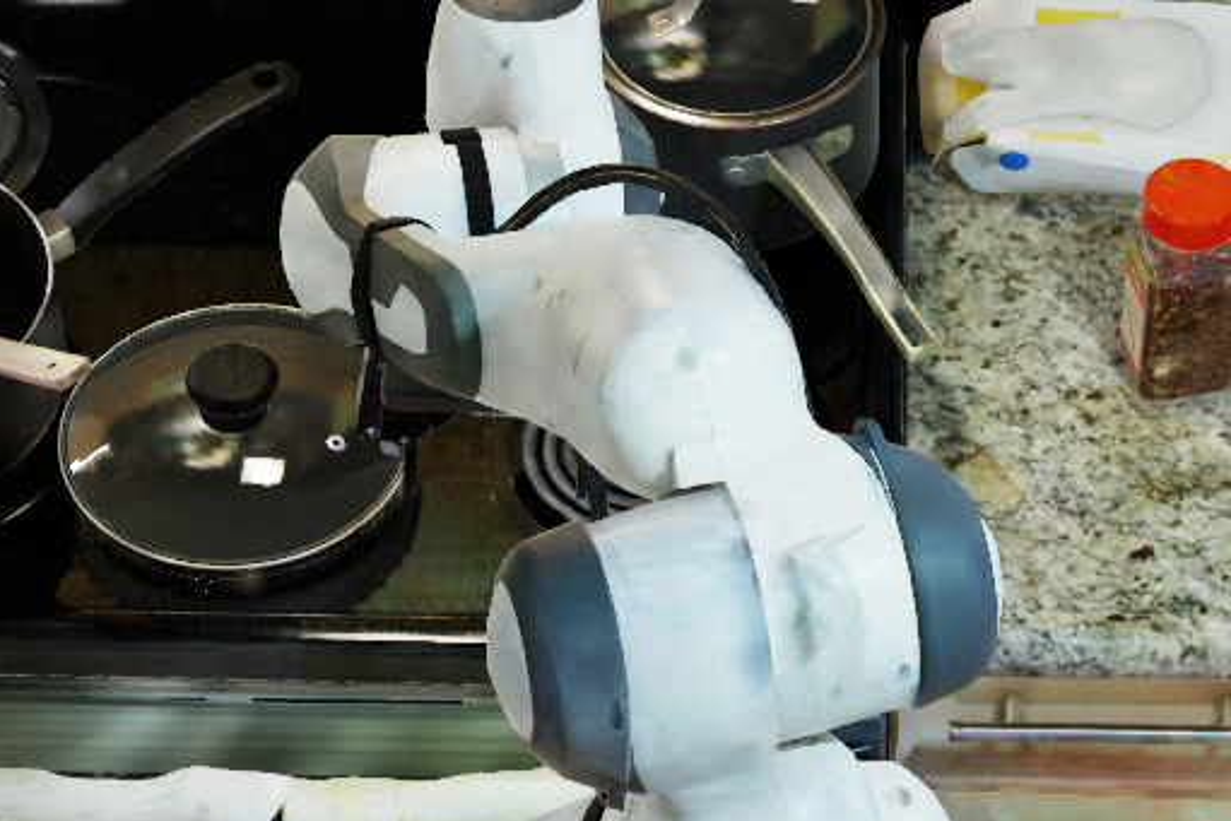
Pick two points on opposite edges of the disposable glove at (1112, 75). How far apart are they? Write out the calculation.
Real size ≈ 13.3 cm
Edge pixels: (990, 83), (1208, 70)
Size in the image = sqrt((1208 - 990)^2 + (83 - 70)^2) = 218 px
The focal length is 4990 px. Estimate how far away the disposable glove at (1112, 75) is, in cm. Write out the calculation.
Distance = focal length * real size / size in the image = 4990 * 13.3 / 218 = 304.4 cm
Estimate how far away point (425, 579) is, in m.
2.835
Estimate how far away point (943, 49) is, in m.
3.060
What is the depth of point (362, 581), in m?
2.837
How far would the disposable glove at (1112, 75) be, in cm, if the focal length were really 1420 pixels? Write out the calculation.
Distance = focal length * real size / size in the image = 1420 * 13.3 / 218 = 86.6 cm
